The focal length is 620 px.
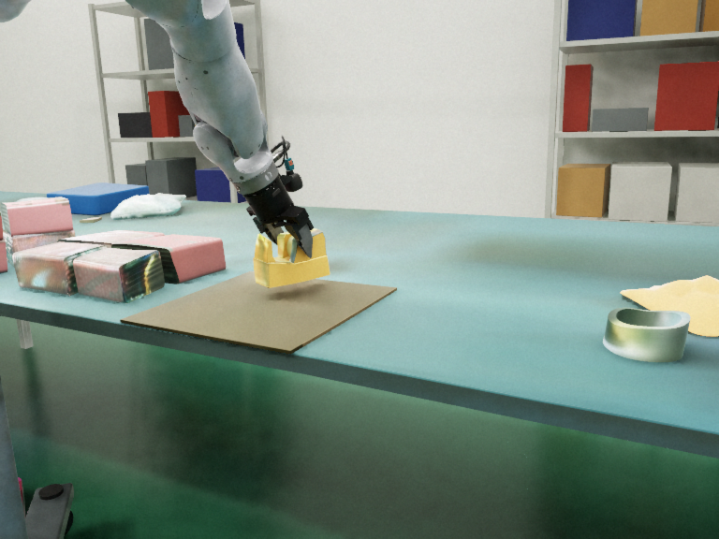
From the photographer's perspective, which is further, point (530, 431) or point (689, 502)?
point (530, 431)

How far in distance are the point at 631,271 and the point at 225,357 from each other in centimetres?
80.7

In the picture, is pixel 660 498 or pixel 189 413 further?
pixel 189 413

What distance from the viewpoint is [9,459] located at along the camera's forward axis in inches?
40.61

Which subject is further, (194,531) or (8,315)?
(194,531)

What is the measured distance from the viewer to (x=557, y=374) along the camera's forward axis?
74.8 centimetres

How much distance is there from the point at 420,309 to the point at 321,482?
101.4cm

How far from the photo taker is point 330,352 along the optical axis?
32.99 inches

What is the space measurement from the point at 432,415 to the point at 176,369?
1167mm

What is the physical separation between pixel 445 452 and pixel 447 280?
38.30 inches

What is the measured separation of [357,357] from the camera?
816mm

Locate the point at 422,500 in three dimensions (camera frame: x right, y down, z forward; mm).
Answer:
(177, 645, 1735)

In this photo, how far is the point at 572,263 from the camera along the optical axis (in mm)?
1300

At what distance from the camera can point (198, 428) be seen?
2.175m

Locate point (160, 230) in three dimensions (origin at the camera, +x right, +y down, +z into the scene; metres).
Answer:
(-0.584, -0.114, 1.822)

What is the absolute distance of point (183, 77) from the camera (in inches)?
32.53

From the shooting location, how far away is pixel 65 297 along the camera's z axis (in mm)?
1140
